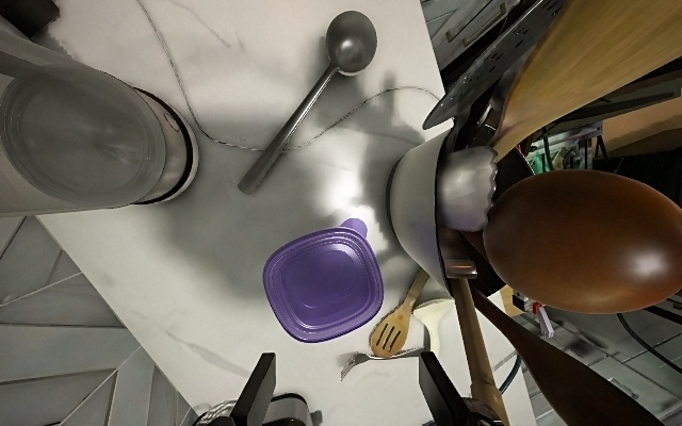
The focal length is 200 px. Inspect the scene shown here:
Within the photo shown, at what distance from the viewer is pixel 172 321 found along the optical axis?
0.340 metres

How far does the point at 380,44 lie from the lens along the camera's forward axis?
0.305 m

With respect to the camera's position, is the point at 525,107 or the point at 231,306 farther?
the point at 231,306

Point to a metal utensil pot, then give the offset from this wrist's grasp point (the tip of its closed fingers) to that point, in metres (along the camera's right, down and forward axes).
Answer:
(407,181), offset (0.080, -0.130, 0.121)

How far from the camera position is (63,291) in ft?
0.926

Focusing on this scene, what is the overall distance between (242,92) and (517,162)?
0.359m

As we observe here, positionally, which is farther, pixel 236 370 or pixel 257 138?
pixel 236 370

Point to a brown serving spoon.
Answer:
(606,218)

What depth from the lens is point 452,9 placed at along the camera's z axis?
429mm

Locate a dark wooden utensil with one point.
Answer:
[562, 387]

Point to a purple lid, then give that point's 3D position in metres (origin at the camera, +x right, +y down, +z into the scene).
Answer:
[329,285], at (-0.017, 0.111, 0.305)

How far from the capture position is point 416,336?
1.341 feet

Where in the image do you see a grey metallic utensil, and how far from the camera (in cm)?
(358, 44), 29.2 cm

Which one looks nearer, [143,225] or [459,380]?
[143,225]

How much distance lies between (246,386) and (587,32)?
18.9cm

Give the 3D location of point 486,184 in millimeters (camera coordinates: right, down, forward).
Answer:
(96, -19, 133)

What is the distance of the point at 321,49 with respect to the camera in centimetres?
29.6

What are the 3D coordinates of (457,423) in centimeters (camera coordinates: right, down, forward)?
(4.7, 8.6, 8.2)

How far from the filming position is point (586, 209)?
93 millimetres

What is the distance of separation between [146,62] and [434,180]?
40.1cm

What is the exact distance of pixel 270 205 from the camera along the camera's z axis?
32.6 cm

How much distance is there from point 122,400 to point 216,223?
281 millimetres
